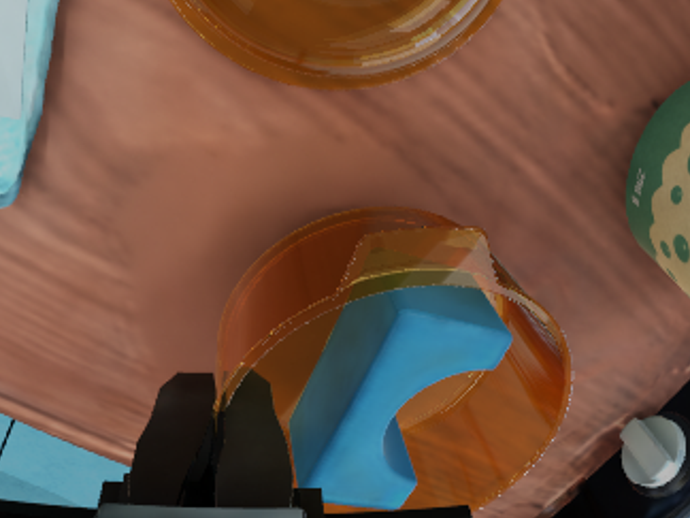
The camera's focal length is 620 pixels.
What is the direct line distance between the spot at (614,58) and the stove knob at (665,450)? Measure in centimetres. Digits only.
15.3
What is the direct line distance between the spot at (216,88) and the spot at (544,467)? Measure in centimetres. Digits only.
20.0
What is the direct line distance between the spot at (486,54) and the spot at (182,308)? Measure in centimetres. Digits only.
10.7
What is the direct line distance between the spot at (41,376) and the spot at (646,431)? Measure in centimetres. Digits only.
22.4
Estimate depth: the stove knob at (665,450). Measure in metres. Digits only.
0.216
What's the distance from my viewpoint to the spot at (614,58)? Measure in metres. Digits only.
0.152
